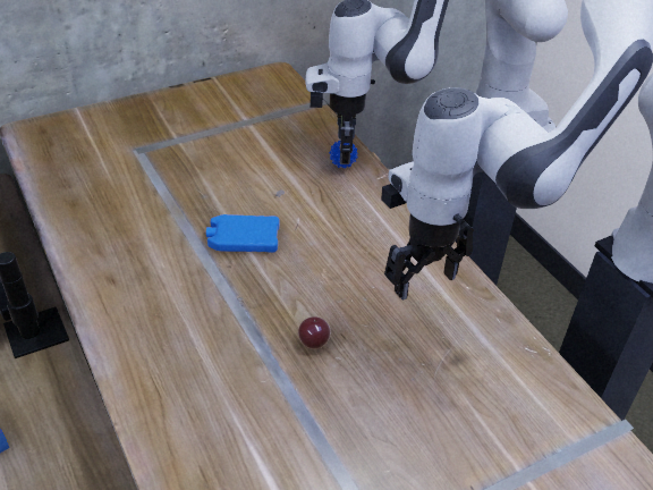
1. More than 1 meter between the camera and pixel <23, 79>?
Yes.
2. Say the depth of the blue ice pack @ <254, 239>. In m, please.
About 1.49 meters.
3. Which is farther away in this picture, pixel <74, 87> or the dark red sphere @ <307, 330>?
Pixel <74, 87>.
